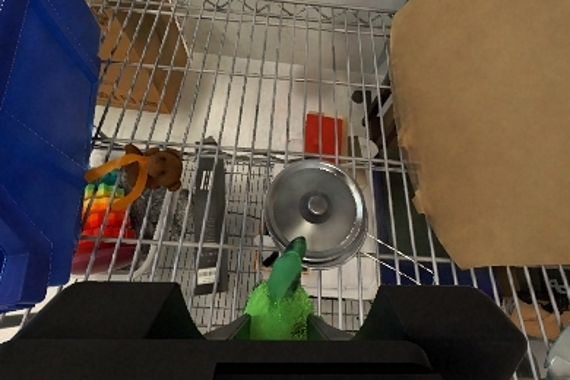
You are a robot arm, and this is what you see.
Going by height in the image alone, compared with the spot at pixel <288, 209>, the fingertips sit lower.
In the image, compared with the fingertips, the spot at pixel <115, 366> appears lower.
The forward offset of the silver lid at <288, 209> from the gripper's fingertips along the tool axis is 0.11 m.
